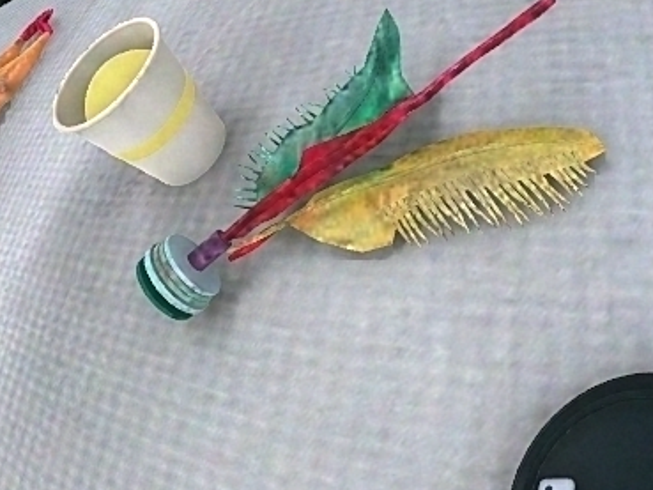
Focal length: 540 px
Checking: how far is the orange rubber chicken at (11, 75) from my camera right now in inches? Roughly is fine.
~18 in
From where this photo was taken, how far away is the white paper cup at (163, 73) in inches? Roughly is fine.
~9 in
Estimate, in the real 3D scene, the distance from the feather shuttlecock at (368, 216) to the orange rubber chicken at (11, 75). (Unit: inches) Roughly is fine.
~17 in
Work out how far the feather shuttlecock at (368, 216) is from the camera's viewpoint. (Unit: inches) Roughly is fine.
~9 in
